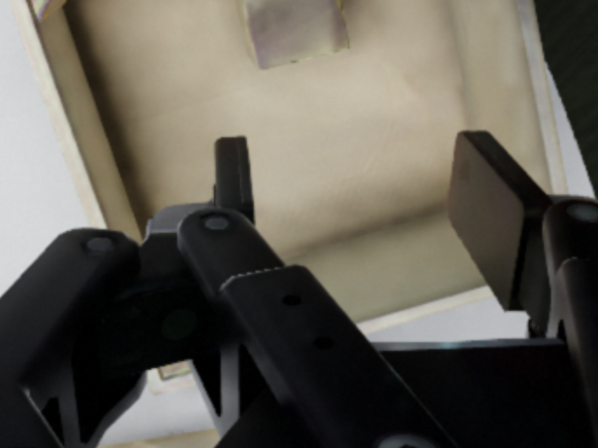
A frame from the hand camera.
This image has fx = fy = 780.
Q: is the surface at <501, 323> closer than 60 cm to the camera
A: Yes
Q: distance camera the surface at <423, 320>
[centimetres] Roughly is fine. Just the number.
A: 31
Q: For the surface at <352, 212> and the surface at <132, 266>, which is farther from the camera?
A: surface at <352, 212>
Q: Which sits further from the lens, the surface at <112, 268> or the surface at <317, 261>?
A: surface at <317, 261>
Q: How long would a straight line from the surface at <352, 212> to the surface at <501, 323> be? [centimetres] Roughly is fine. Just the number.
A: 8
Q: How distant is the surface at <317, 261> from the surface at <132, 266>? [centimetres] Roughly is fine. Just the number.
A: 17
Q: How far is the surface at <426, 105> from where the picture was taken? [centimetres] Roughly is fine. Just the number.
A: 28
